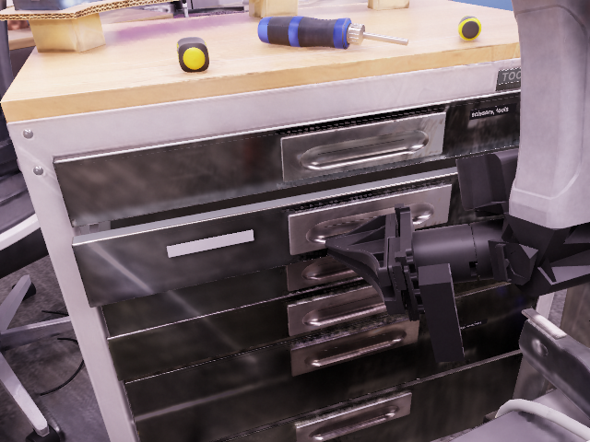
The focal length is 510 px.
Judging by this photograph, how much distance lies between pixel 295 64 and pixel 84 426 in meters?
1.065

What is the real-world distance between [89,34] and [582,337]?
3.848ft

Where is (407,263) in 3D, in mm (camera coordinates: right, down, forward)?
(104, 40, 473)

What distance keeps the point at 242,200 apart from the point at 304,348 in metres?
0.224

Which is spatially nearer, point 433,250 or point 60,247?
point 433,250

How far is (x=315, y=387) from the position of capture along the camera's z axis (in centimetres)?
75.4

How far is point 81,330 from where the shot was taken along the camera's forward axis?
586 millimetres

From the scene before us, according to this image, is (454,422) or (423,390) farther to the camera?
(454,422)

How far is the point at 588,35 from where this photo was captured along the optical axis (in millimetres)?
348

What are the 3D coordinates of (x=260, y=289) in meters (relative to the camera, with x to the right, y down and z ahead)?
(-0.043, 0.085, 0.636)

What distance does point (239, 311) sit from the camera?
641mm

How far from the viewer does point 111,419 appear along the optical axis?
0.661 m

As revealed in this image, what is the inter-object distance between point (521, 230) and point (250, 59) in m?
0.337

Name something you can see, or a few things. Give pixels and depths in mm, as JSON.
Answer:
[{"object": "blue screwdriver", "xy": [316, 36], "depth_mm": 589}, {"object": "drawer", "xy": [135, 168], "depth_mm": 509}]

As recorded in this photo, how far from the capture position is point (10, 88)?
1.619 feet

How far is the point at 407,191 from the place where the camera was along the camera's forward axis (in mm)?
593

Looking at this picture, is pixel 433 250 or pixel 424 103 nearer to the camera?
pixel 433 250

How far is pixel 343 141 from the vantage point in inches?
22.29
